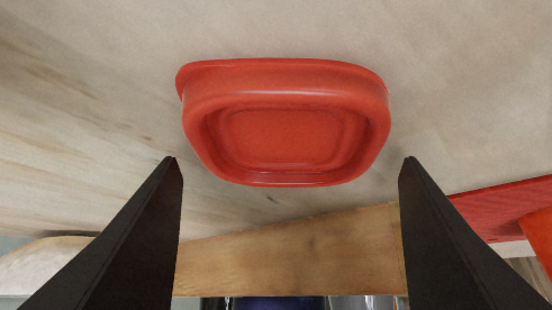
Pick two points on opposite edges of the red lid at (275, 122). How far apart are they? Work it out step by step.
Actual span ~ 6.0 cm
Endpoints: (181, 122), (391, 122)
Span in the image = 391 - 181 = 210 px
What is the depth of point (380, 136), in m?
0.081
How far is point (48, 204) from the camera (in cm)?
18.1
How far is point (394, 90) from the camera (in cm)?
8.1
